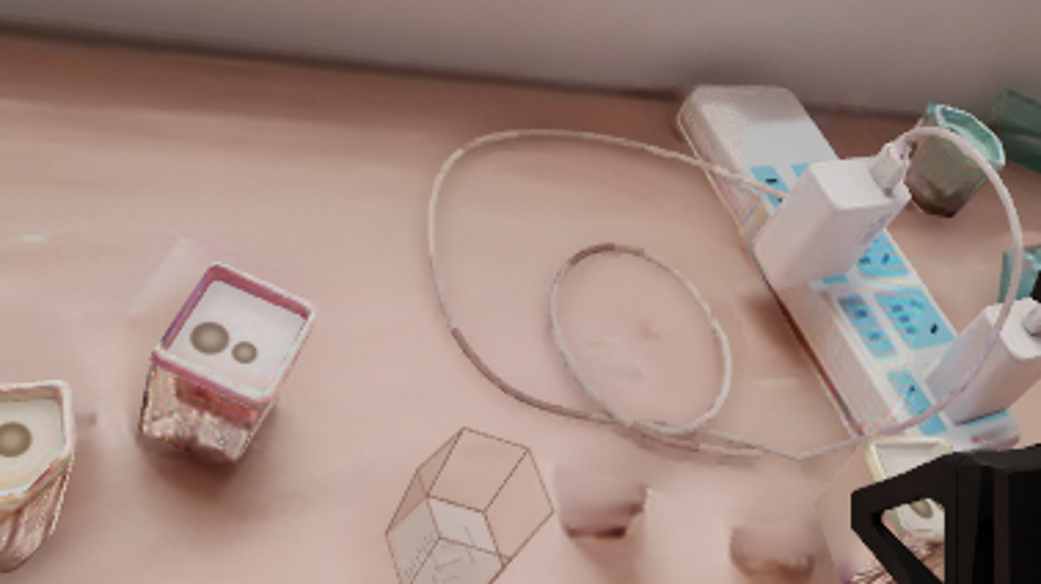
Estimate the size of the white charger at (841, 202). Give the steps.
True size ≈ 8.5 cm
Endpoints: (771, 286), (892, 143)
Apparent size = sqrt((892 - 771)^2 + (286 - 143)^2) = 187 px
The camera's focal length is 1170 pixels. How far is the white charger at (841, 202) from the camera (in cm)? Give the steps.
Distance from the camera = focal length * true size / apparent size = 1170 * 8.5 / 187 = 53.2 cm
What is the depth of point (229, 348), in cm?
37.4
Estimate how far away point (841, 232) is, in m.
0.523
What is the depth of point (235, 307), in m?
0.385
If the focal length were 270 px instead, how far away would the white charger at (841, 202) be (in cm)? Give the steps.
Distance from the camera = focal length * true size / apparent size = 270 * 8.5 / 187 = 12.3 cm
